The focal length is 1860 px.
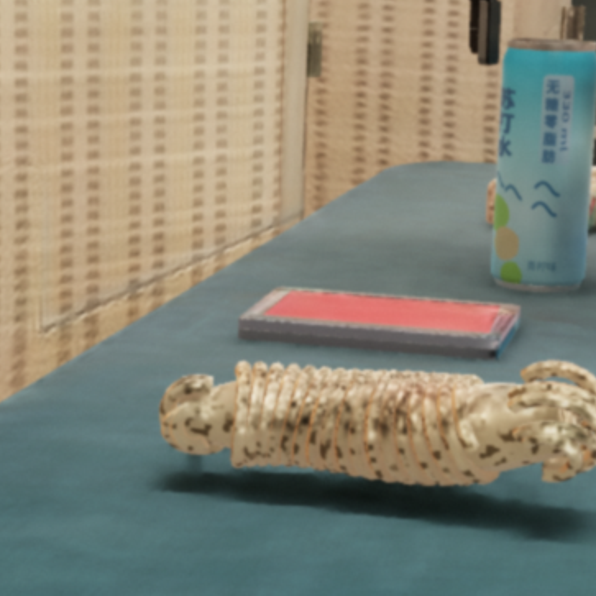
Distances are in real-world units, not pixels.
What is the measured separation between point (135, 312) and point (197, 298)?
28.7cm

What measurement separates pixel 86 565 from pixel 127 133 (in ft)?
2.390

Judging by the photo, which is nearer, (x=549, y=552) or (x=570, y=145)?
(x=549, y=552)

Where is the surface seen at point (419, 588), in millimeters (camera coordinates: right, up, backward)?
(38, -92, -588)

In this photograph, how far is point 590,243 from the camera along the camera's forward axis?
1.292m

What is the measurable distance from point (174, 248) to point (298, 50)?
0.190 m

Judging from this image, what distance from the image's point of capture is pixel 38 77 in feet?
4.022

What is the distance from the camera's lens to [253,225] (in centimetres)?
141.3

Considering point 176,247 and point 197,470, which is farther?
point 176,247

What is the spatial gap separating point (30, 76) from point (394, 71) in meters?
0.632

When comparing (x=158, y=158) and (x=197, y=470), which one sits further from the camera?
(x=158, y=158)

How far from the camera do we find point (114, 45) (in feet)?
4.182

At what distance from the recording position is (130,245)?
1.314 meters

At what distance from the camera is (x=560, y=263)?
1095 mm

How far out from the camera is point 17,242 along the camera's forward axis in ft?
4.042

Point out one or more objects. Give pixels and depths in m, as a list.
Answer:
- red flat case [449,319]: 0.956 m
- blue drink can [545,233]: 1.090 m

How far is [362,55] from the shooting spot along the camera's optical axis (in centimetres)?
179.3

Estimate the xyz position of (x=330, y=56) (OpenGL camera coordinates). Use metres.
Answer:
(0.032, 0.233, -1.800)
